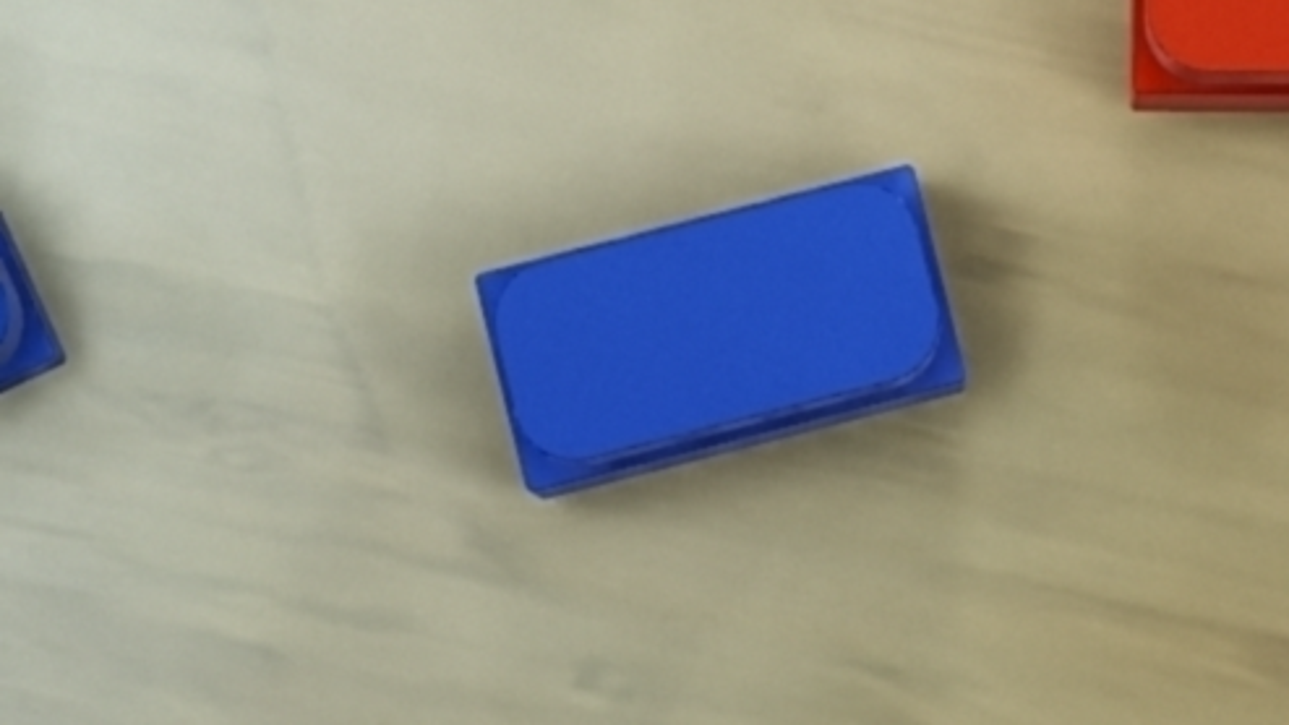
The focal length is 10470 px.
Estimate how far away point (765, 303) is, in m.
1.438
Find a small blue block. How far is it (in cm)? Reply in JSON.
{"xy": [687, 324], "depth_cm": 143.7}
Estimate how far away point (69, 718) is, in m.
1.485
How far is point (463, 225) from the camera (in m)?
1.496
